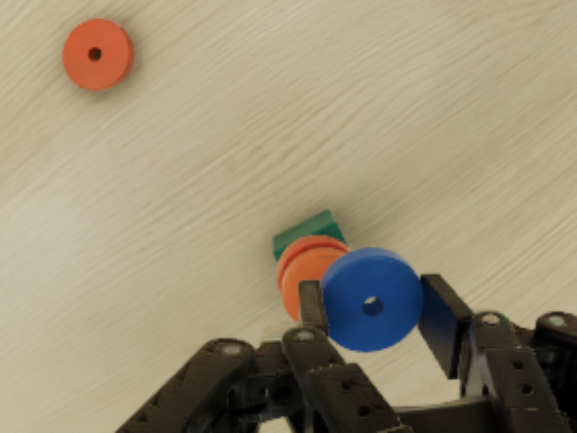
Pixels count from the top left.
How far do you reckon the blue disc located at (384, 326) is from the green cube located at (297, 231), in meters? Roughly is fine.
0.09
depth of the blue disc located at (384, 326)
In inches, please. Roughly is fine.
6
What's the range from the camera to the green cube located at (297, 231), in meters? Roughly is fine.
0.24
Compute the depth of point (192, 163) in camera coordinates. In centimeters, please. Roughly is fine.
24
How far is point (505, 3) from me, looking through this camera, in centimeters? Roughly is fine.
23
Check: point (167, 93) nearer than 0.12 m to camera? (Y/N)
N
